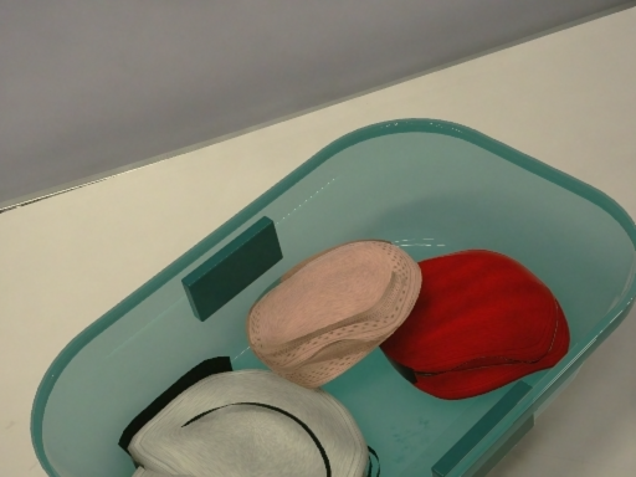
Is the camera more than 0.29 m away from the beige pink bra at [293, 324]? Answer: yes
Which of these is closer to the viewer: the spot at pixel [265, 231] or the spot at pixel [13, 240]? Answer: spot at pixel [265, 231]
what is distance of the spot at pixel [57, 204] to the camera
(Unit: m) Number only. Answer: 0.878
For the log: distance between the spot at pixel [427, 71] and the beige pink bra at [293, 324]? (Unit: m) Number only. Answer: 0.380
Does the spot at pixel [124, 172] sit beyond the 1.2 m mark from the camera? Answer: no
how far is it the spot at pixel [265, 231] to the spot at pixel [312, 461]
(Unit: m) Number only. Answer: 0.167
Compare the depth of the spot at pixel [427, 71] and the spot at pixel [312, 461]. Which is farther? Answer: spot at pixel [427, 71]
From the camera, how far is the spot at pixel [140, 237]? (Unit: m) Number only. Answer: 0.831
